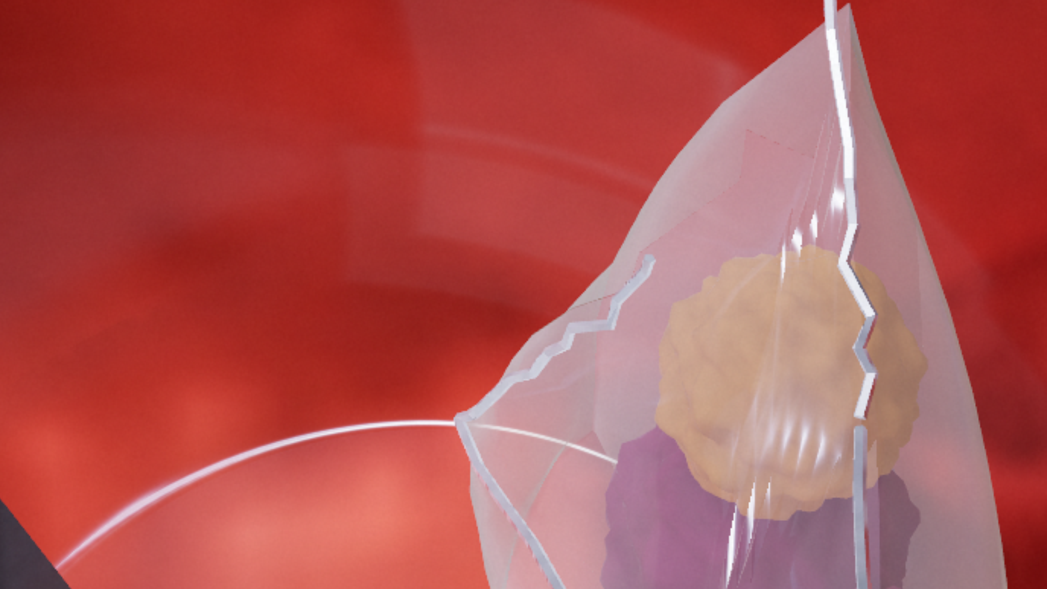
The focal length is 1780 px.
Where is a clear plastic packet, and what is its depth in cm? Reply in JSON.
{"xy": [752, 432], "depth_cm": 9.9}
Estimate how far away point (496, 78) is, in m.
0.150
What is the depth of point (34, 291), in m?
0.153
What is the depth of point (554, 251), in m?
0.157
